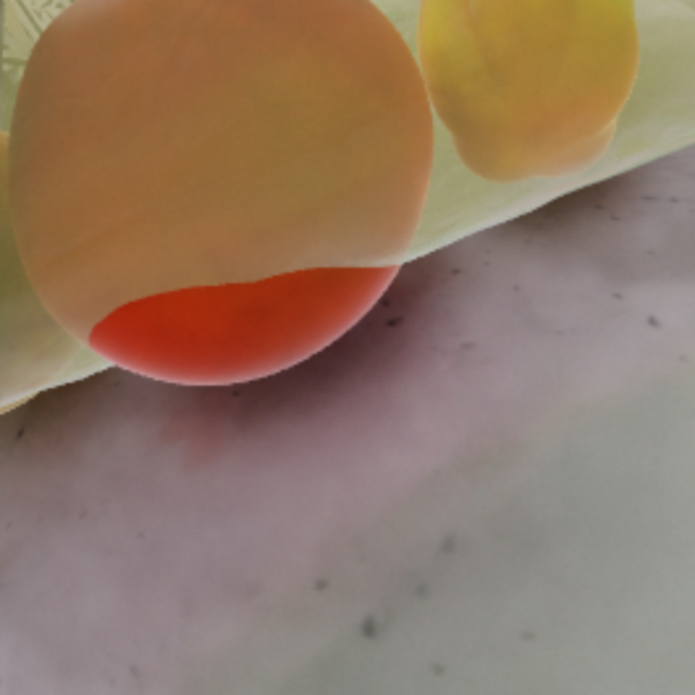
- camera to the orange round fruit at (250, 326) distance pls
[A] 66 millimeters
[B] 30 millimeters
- [A]
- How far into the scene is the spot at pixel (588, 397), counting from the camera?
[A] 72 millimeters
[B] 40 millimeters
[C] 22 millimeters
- [A]
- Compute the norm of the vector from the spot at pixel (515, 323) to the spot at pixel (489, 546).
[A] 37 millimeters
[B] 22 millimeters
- [A]
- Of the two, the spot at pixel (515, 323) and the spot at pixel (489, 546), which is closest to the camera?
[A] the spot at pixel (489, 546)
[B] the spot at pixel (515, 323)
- [A]
